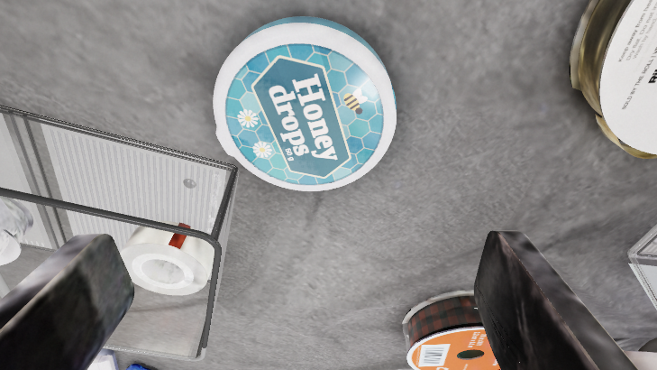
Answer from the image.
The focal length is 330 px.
> Estimate the true distance between the spot at pixel (86, 287) and the spot at pixel (56, 81). Roughly is fine.
The direct distance between the spot at pixel (86, 287) and the spot at pixel (56, 81) works out to 13 cm.
> What's the range from the camera to the spot at pixel (86, 287)? Roughly is fine.
Along the camera's viewing axis, the spot at pixel (86, 287) is 7 cm out.
> How far is the spot at pixel (586, 264) from me, looking through this camera? Roughly is fine.
By my estimate, the spot at pixel (586, 264) is 22 cm from the camera.
> In this image, is the spot at pixel (488, 147) over 35 cm away from the camera? Return a boolean.
false
> Less than 30 cm between the lens and the spot at pixel (147, 80)? Return a boolean.
true
> How distant is the spot at pixel (488, 147) from the spot at pixel (444, 89)? Roughly is fine.
The straight-line distance between the spot at pixel (444, 89) and the spot at pixel (488, 147) is 4 cm.
> What's the camera's distance to the spot at pixel (444, 89)? Roughly is fine.
Relative to the camera, the spot at pixel (444, 89) sits at a depth of 14 cm.
> Along the viewing direction, how far away is the spot at pixel (56, 81)? Roughly is fine.
The estimated depth of the spot at pixel (56, 81) from the camera is 15 cm.
